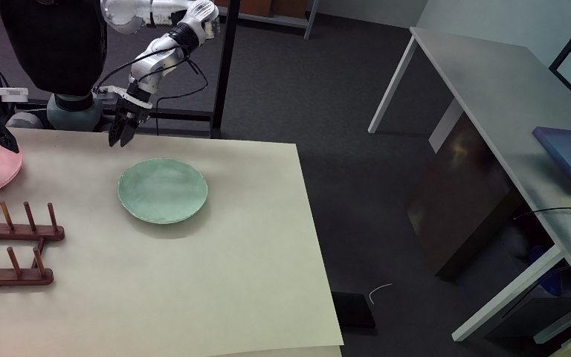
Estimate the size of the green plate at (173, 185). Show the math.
Physical size: about 19.1 cm
Edges: (117, 191), (207, 191)
Apparent size = 207 - 117 = 90 px
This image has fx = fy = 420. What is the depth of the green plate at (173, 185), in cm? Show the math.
Distance from the camera = focal length * physical size / apparent size = 420 * 19.1 / 90 = 89.1 cm
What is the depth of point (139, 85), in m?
0.870
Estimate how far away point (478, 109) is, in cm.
178.2
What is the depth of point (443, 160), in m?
1.975
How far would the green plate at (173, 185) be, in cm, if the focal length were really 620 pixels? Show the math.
Distance from the camera = focal length * physical size / apparent size = 620 * 19.1 / 90 = 131.6 cm
